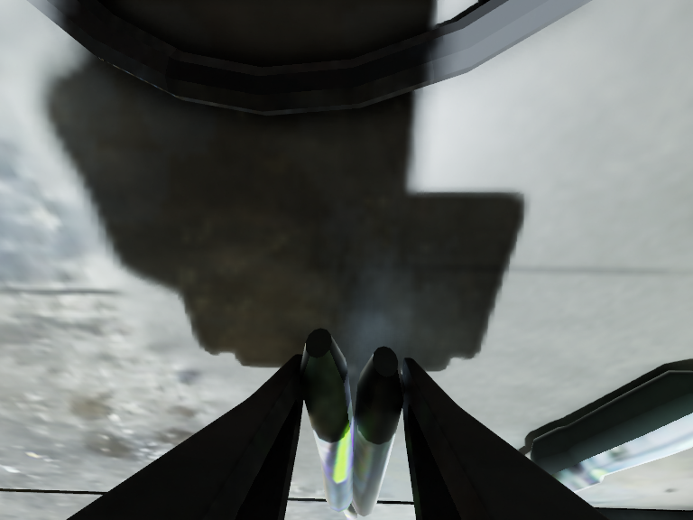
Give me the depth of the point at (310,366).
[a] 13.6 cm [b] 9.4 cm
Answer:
[b]
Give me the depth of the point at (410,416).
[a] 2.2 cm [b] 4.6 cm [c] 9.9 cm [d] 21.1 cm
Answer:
[c]
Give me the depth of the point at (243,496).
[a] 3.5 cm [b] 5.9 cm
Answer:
[b]
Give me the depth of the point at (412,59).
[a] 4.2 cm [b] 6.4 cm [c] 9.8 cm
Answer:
[b]
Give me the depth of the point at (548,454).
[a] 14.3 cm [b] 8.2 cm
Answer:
[a]
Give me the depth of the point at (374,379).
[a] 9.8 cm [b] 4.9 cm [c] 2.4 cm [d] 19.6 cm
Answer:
[a]
